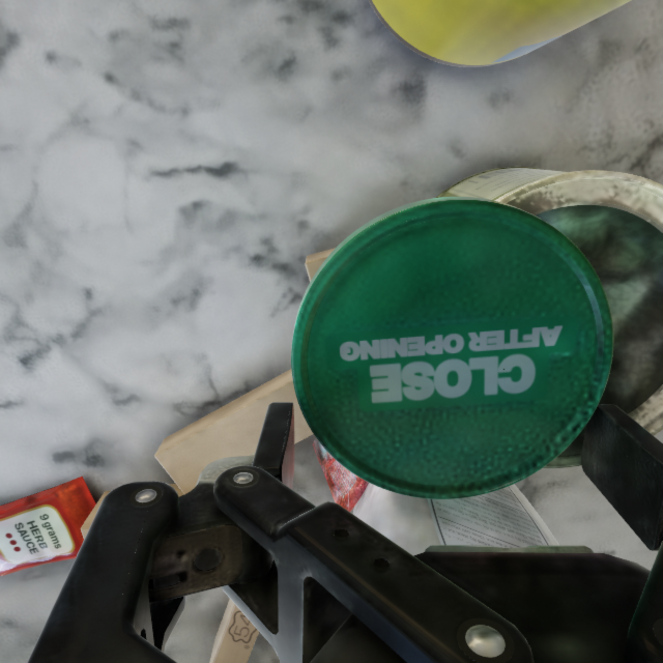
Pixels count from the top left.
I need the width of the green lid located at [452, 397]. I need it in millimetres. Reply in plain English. Maybe 85 millimetres.
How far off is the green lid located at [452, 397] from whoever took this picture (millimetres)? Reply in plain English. About 147 millimetres.
